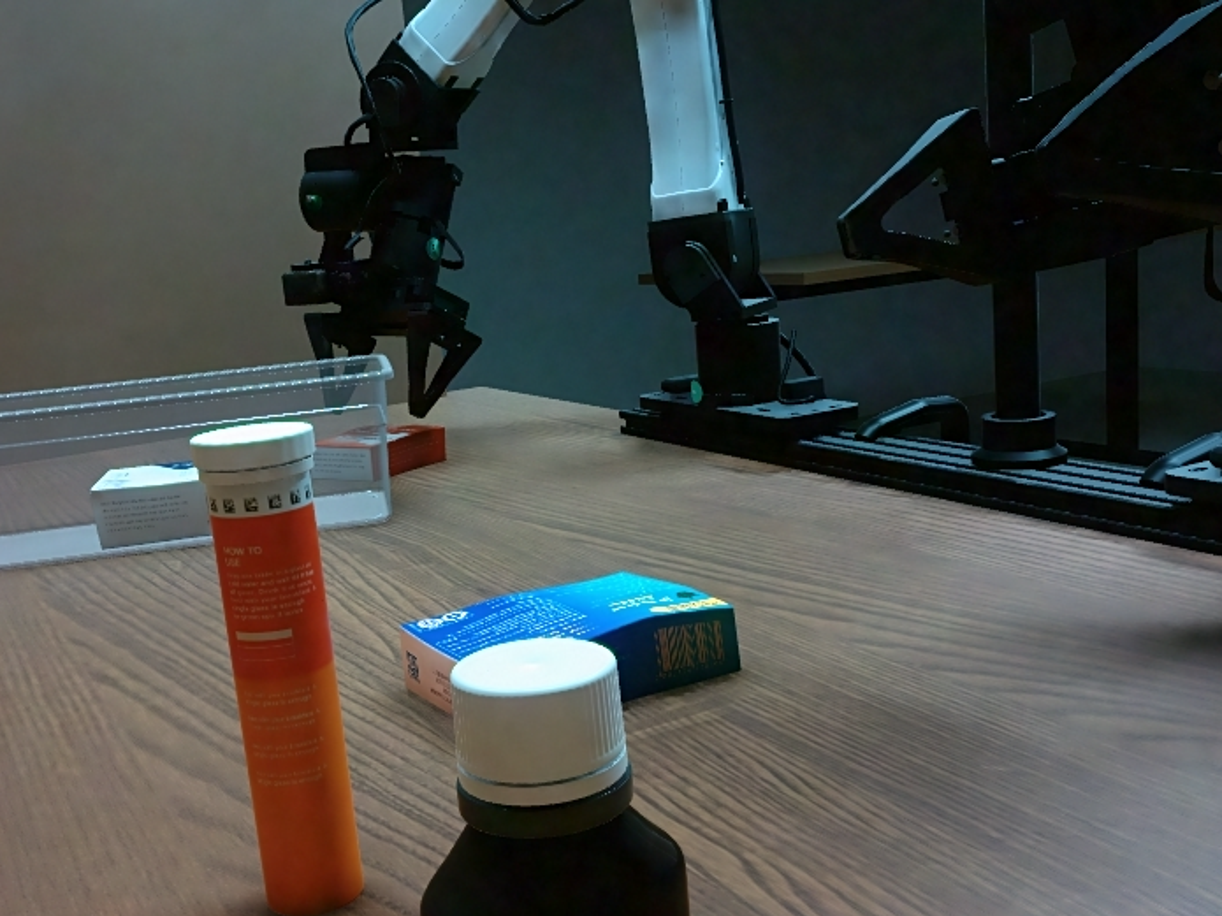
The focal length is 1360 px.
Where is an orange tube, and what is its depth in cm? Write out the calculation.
Pixel: (315, 874)
Endpoints: (257, 483), (319, 915)
Size in the image = sqrt((319 - 257)^2 + (915 - 483)^2) = 436 px
Actual size: about 12.4 cm
Depth = focal length * actual size / size in the image = 1360 * 12.4 / 436 = 38.7 cm
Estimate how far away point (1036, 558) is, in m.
0.67
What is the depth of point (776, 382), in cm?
100.3
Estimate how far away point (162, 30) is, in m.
1.32
